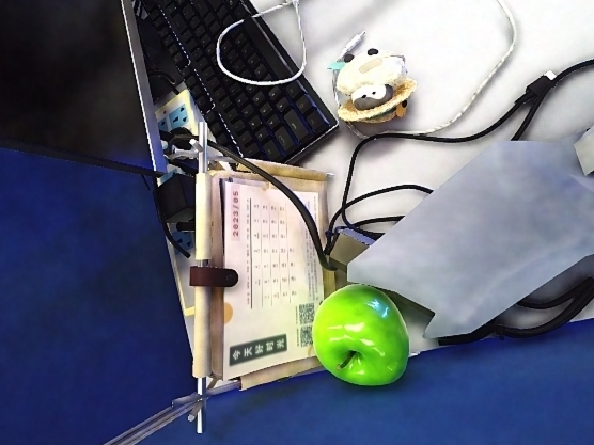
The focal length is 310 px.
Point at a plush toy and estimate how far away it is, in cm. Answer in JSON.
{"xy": [385, 90], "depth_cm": 28.8}
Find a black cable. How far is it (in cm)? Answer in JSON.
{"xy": [303, 212], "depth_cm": 25.7}
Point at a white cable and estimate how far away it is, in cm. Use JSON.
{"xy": [513, 24], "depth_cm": 27.3}
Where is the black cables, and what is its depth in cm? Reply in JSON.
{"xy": [588, 290], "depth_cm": 23.4}
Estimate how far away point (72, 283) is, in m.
0.348
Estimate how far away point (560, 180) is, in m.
0.225
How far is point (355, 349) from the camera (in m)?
0.245
